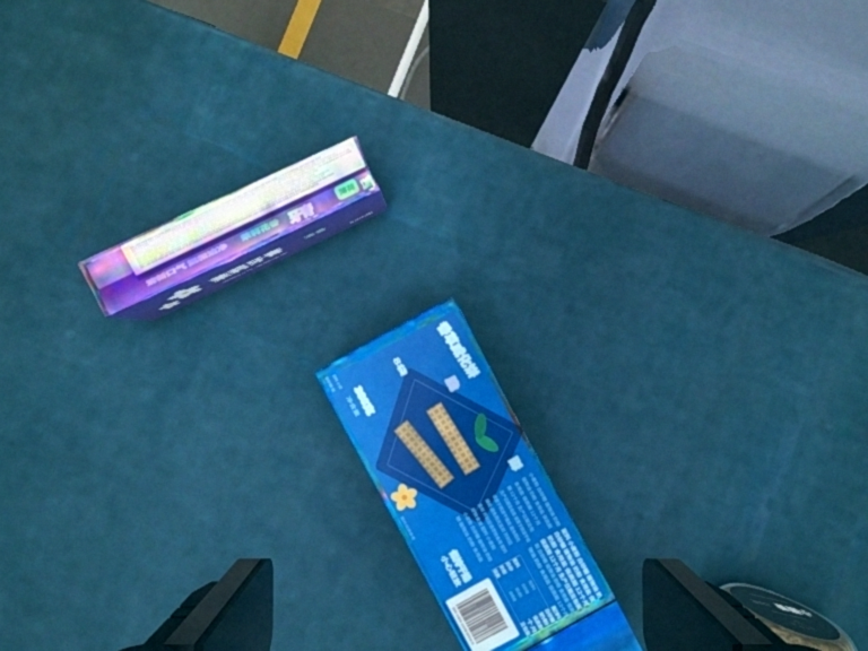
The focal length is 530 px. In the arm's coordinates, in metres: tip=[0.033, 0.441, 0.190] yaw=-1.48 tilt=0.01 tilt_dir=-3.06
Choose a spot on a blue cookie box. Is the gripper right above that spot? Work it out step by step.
Blue cookie box: at (422, 436)
Going straight down, the gripper lands at: (442, 430)
Error right in the image ≈ -0.012 m
Error up in the image ≈ -0.003 m
Image right, in the arm's axes = (cos(yaw), sin(yaw)) = (cos(-1.48), sin(-1.48)) = (0.091, -0.996)
Image up, in the arm's axes = (-sin(yaw), cos(yaw)) = (0.996, 0.091)
Move = error right × image right + error up × image up = -0.012 × (0.091, -0.996) + (-0.003) × (0.996, 0.091) = (-0.004, 0.012) m
Target = tip + move = (0.033, 0.441) + (-0.004, 0.012) = (0.029, 0.453) m
Distance to move = √((-0.004)² + 0.012²) = 0.013 m
Lined up (within 0.02 m)? 0.013 < 0.02, so yes
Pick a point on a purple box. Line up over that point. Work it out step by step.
Purple box: at (283, 210)
Going straight down, the gripper lands at: (442, 430)
Error right in the image ≈ -0.098 m
Error up in the image ≈ 0.136 m
Image right, in the arm's axes = (cos(yaw), sin(yaw)) = (cos(-1.48), sin(-1.48)) = (0.091, -0.996)
Image up, in the arm's axes = (-sin(yaw), cos(yaw)) = (0.996, 0.091)
Move = error right × image right + error up × image up = -0.098 × (0.091, -0.996) + 0.136 × (0.996, 0.091) = (0.127, 0.110) m
Target = tip + move = (0.033, 0.441) + (0.127, 0.110) = (0.160, 0.551) m
Distance to move = √(0.127² + 0.110²) = 0.168 m
Lined up before the move (within 0.02 m)? 0.168 ≥ 0.02, so no
